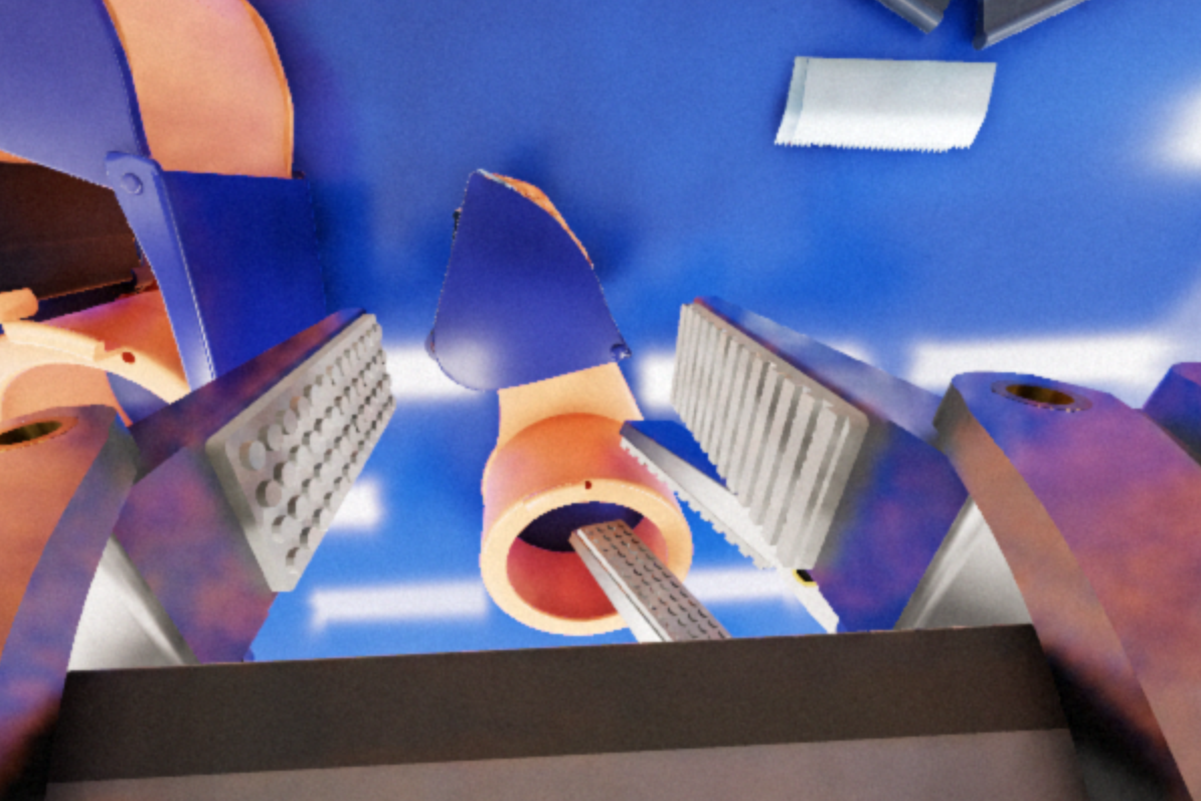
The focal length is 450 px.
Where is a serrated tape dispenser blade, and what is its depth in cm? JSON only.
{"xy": [930, 107], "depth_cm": 12.8}
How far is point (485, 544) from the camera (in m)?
0.151
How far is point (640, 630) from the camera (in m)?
0.132
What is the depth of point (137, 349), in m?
0.114
